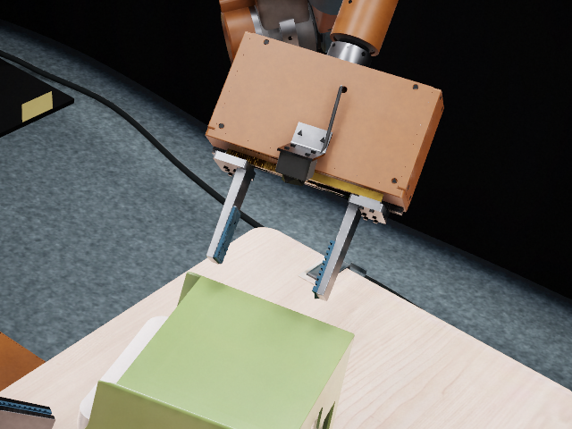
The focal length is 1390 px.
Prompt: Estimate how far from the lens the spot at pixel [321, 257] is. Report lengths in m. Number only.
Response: 1.32

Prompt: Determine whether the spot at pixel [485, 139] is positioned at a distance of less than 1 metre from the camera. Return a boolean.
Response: False

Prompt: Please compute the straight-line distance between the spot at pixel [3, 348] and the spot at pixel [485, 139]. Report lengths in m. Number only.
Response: 0.99

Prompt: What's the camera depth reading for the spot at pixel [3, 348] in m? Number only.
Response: 1.68

